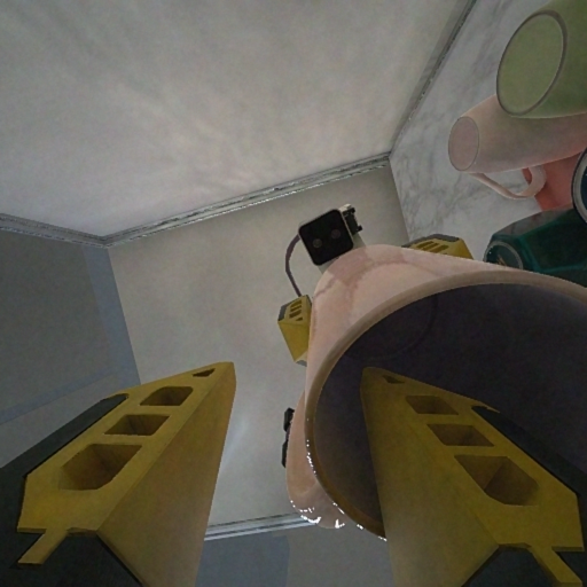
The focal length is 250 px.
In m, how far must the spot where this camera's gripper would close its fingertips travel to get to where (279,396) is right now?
0.79

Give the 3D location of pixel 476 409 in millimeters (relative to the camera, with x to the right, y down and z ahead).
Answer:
(47, 30, 63)

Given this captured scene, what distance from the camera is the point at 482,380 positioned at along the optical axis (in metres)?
0.11

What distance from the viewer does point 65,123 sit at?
385 mm

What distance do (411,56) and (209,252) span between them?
69.2 cm

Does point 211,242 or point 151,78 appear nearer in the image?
point 151,78

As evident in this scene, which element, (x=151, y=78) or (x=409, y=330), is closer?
(x=409, y=330)

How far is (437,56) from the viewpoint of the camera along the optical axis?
1.426 ft

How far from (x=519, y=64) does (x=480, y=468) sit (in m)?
0.27

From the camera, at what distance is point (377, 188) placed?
2.547ft

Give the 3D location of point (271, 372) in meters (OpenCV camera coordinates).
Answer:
(-0.075, 0.262, 0.825)

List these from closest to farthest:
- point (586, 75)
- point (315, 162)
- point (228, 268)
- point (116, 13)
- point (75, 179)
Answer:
point (586, 75), point (116, 13), point (75, 179), point (315, 162), point (228, 268)

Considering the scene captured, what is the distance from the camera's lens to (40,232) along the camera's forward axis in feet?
2.10

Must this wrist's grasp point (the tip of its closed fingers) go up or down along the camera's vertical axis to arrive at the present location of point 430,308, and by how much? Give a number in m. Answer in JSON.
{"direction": "up", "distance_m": 0.020}

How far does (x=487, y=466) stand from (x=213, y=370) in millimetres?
75

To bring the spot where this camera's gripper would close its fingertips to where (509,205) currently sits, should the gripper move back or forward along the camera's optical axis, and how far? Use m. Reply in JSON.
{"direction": "forward", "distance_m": 0.248}

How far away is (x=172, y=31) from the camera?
29.9cm

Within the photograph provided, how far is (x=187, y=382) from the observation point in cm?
7.5

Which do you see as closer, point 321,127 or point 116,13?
point 116,13

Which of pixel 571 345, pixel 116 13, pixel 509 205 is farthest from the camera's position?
pixel 509 205

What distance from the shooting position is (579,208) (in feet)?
0.59

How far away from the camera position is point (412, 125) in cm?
54.8

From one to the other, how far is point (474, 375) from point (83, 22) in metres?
0.49

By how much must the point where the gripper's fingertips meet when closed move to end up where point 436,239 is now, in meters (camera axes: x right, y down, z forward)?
(0.105, -0.071, 0.088)

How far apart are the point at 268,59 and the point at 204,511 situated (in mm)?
501

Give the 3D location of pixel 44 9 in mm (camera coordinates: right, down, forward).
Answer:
(-255, -290, 253)

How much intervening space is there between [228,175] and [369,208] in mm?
432
